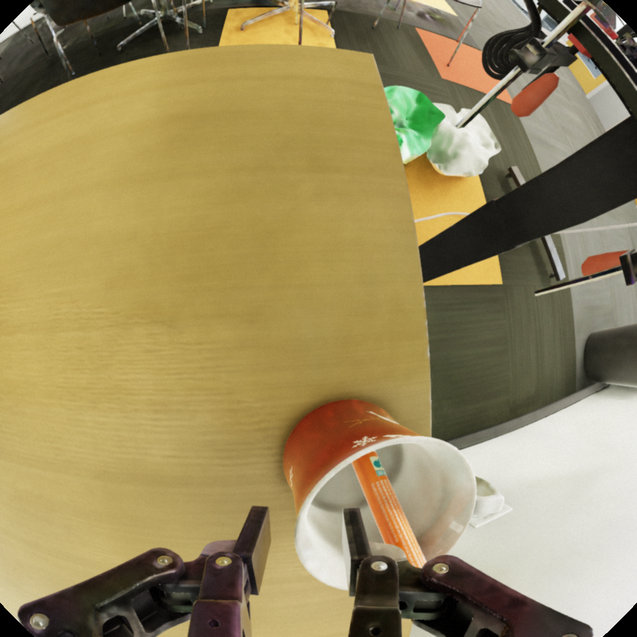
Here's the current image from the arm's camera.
How far is the point at (89, 472) from the point at (222, 269), in mm?
~200 millimeters

depth check: the point at (70, 530) beyond the point at (464, 595)?
yep

The point at (70, 530) is how far from the point at (94, 528), in mm?
~37 millimeters

depth check: the point at (520, 394) vs the point at (222, 269), which is farther
the point at (520, 394)

Can you estimate how far the point at (168, 435) is from the point at (520, 394), in mm?
~1382 millimeters

